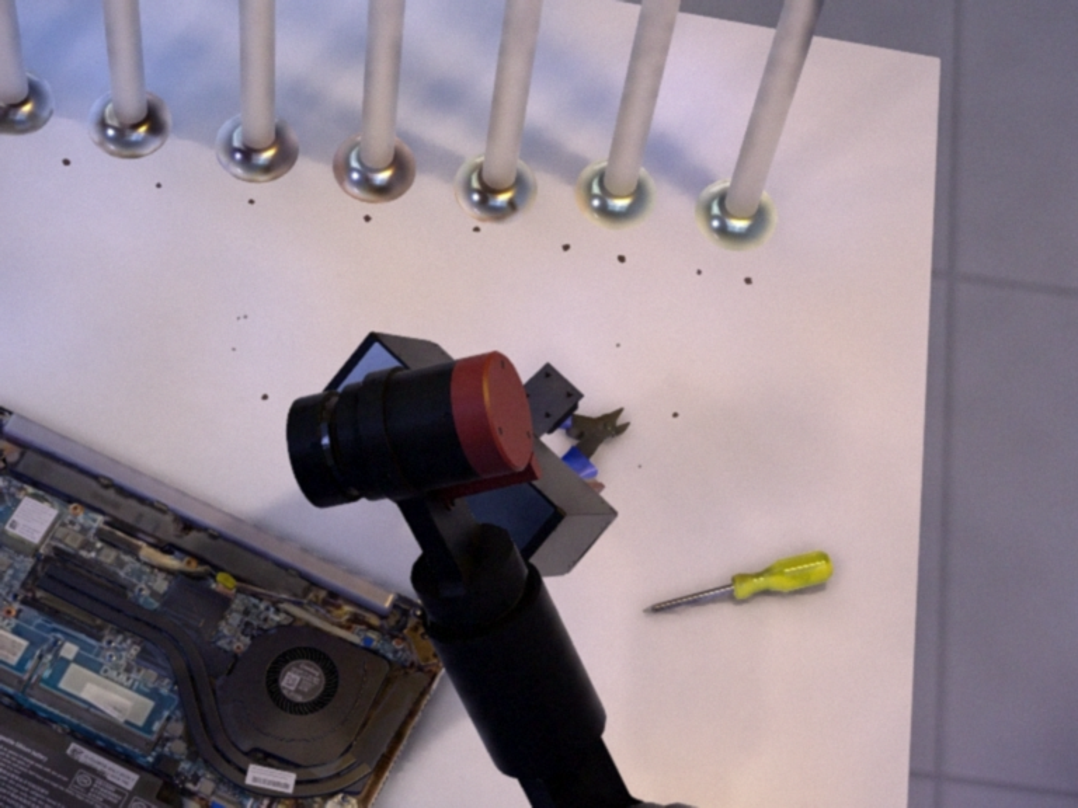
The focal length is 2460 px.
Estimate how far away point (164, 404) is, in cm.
144.4
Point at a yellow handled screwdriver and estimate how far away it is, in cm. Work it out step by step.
Pixel: (813, 567)
Edges: (643, 610), (830, 563)
Size in pixels = √((830 - 643)² + (610 - 563)²) = 193 px
Real size ≈ 11.1 cm
Distance from the camera = focal length · real size / size in pixels = 2460 · 11.1 / 193 = 141.5 cm
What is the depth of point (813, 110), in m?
1.589
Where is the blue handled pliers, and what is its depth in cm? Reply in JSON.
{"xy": [597, 431], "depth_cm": 145.5}
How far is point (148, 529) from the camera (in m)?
1.387
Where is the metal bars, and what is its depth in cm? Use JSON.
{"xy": [723, 213], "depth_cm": 152.8}
